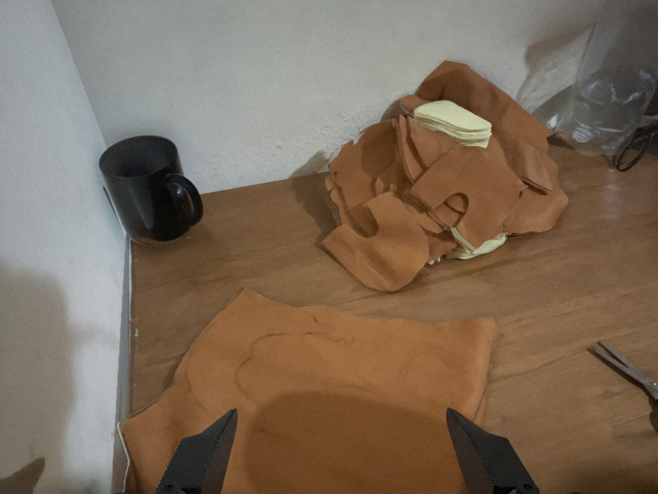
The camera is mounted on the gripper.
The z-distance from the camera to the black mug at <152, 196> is 54.5 cm.
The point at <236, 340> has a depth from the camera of 49.8 cm.
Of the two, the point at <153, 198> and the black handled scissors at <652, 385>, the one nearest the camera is the black handled scissors at <652, 385>.
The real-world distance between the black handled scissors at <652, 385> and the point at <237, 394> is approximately 37.7 cm.
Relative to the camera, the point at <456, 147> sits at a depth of 60.7 cm.
